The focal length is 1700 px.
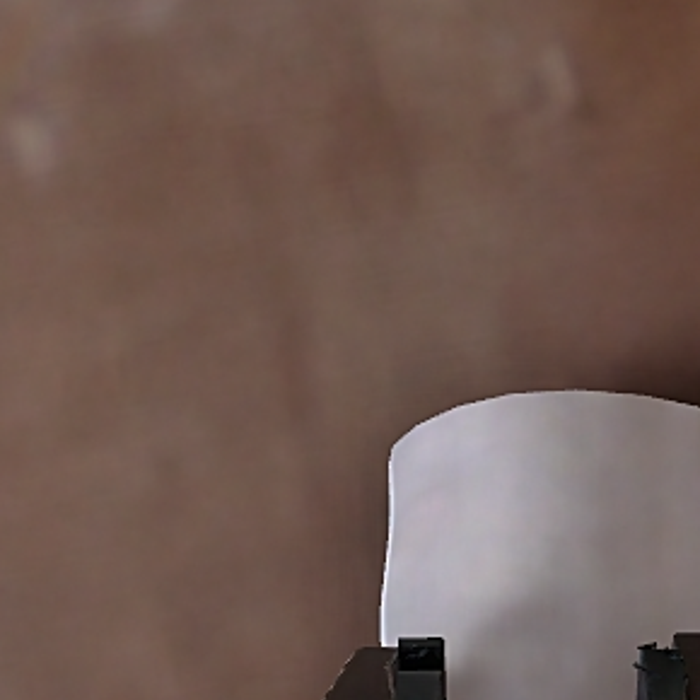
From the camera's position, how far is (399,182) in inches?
5.79

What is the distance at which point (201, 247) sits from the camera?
146 mm

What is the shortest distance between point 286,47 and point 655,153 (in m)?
0.03

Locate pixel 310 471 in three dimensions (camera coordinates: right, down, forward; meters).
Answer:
(-0.003, 0.010, 0.140)

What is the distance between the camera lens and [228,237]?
147 mm

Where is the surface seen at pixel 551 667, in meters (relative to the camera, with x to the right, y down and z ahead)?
(0.012, 0.019, 0.104)

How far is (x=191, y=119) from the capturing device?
150 mm

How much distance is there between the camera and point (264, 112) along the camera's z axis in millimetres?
150

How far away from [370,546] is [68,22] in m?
0.06

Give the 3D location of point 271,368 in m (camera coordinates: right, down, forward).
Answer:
(-0.006, 0.001, 0.143)

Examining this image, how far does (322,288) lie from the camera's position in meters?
0.14

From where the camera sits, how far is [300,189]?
14.7 cm

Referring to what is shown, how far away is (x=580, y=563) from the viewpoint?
0.352 ft

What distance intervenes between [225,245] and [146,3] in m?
0.03

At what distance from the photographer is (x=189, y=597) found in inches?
5.41
